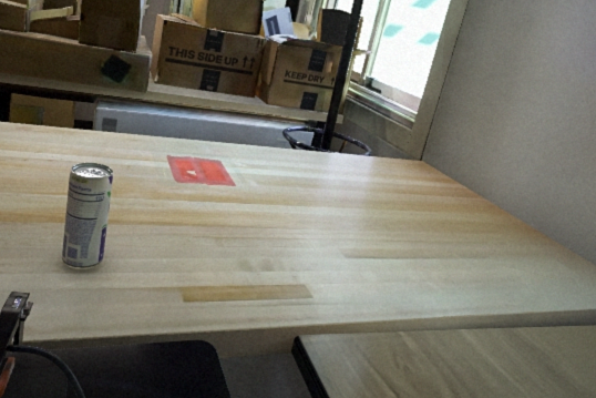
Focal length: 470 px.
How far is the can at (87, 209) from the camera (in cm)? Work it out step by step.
Real span ≈ 14.0 cm
Endpoints: (82, 269), (92, 163)
Span in the image = √((92 − 82)² + (269 − 163)²) = 106 px
Distance from the camera = focal length × real span / span in the image = 470 × 14.0 / 106 = 62.1 cm
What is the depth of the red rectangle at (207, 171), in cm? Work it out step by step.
Real span ≈ 19.1 cm
Endpoints: (156, 167), (241, 174)
Span in the image = √((241 − 156)² + (174 − 167)²) = 85 px
Distance from the camera = focal length × real span / span in the image = 470 × 19.1 / 85 = 105.6 cm
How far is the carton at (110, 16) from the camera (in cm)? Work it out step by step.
Real span ≈ 20.0 cm
Endpoints: (80, 14), (141, 19)
Span in the image = √((141 − 80)² + (19 − 14)²) = 61 px
Distance from the camera = focal length × real span / span in the image = 470 × 20.0 / 61 = 154.1 cm
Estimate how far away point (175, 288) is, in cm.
62.9
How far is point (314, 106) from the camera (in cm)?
202.1
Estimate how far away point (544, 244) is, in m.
1.059
